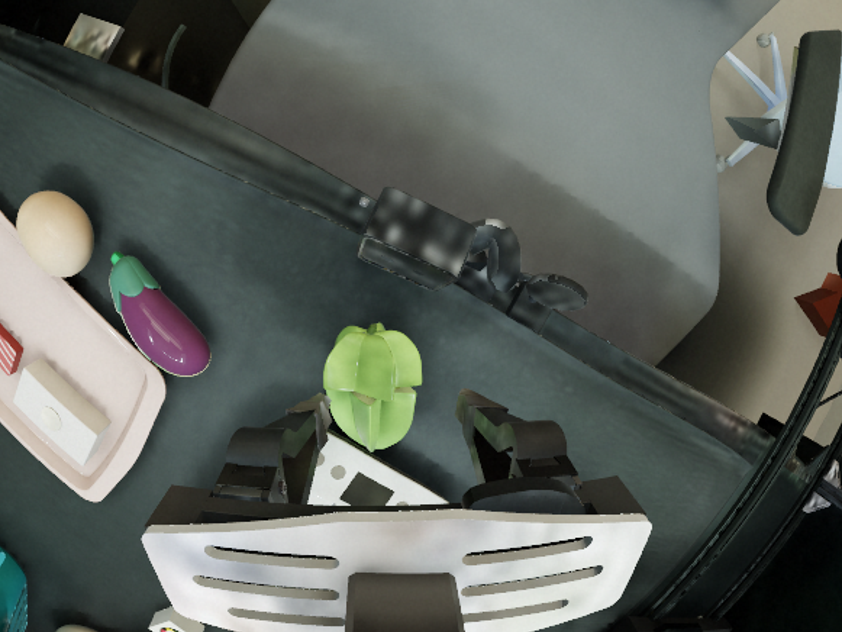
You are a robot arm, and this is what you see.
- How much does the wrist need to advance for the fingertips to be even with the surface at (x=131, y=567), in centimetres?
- About 2.8 centimetres, forward only.
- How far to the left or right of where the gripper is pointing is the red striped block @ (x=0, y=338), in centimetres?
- Approximately 27.9 centimetres to the left.
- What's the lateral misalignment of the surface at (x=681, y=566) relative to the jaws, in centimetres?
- About 31.8 centimetres to the right, I think.
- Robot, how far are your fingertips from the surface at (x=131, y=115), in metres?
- Distance is 0.228 metres.
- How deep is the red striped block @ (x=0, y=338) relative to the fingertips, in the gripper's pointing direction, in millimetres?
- Still 12 millimetres.
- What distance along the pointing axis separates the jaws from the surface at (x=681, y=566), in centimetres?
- That'd be 5.5 centimetres.
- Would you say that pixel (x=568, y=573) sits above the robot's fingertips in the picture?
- No.
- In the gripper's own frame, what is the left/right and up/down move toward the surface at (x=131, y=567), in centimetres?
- Move 22.8 centimetres to the left and 19.5 centimetres down.
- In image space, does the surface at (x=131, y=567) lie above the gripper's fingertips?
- No.
